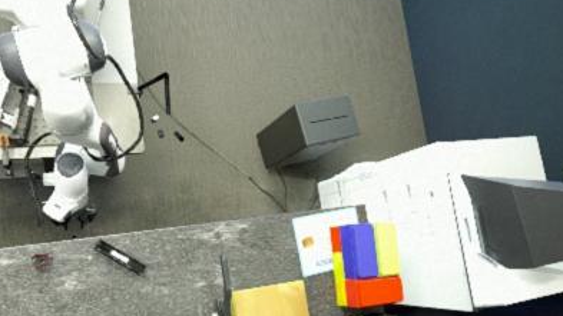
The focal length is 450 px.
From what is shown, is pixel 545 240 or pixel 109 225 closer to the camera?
pixel 545 240

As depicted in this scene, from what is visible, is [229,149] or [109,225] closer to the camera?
[109,225]

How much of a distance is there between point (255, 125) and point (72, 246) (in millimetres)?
1502

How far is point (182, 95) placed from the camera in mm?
2511

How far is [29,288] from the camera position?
1.24 metres

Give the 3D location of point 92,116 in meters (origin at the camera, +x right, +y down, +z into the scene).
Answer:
(-0.443, -0.097, 1.037)

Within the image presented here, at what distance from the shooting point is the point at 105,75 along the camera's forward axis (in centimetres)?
159.0

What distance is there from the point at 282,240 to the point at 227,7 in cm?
168.6

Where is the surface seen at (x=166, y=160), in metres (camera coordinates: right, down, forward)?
(-0.616, 0.016, 2.385)

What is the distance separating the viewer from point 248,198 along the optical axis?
8.333 feet

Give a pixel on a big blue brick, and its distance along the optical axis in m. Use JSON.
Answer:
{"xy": [358, 262], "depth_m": 1.569}

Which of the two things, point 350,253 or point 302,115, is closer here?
point 350,253

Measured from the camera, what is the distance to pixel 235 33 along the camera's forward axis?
2.75m

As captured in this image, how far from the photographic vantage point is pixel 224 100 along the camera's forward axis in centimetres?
261.4

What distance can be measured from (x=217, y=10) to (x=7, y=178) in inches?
58.82

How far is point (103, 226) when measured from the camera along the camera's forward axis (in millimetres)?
2168

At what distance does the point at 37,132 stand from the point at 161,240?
1.765ft

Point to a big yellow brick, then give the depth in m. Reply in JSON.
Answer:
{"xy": [383, 249], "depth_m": 1.625}

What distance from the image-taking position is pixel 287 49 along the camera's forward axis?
9.463 feet

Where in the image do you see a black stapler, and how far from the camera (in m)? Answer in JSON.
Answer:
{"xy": [113, 253], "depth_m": 1.318}
